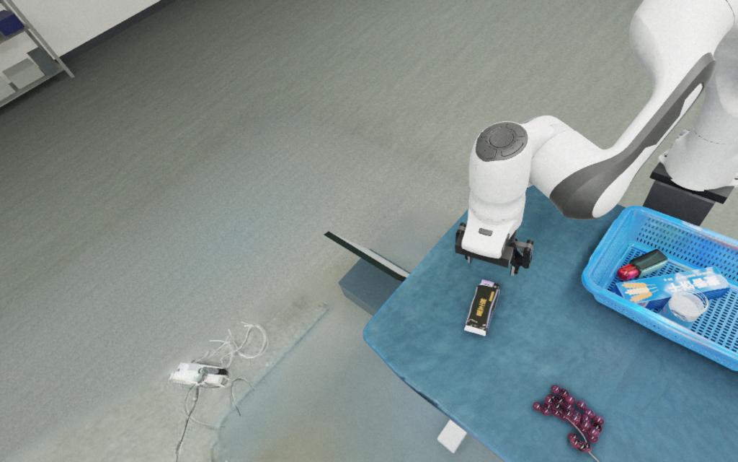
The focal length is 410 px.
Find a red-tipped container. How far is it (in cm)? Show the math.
Pixel: (646, 265)
Edges: (637, 268), (665, 255)
Size in the image = √((665 − 637)² + (268 − 255)²) = 31 px
Real size ≈ 7.2 cm
Distance = focal length × real size / size in the image = 410 × 7.2 / 31 = 95.2 cm
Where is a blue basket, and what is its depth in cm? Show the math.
Pixel: (627, 229)
Edges: (655, 331), (705, 228)
Size in the image = √((705 − 655)² + (331 − 228)²) = 114 px
Real size ≈ 25.0 cm
Distance = focal length × real size / size in the image = 410 × 25.0 / 114 = 89.9 cm
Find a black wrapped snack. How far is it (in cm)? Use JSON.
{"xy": [488, 290], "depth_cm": 95.5}
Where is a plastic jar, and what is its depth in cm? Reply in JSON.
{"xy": [688, 310], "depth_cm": 78.4}
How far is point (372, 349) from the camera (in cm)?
96.9
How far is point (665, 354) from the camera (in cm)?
83.1
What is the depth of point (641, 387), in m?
0.804
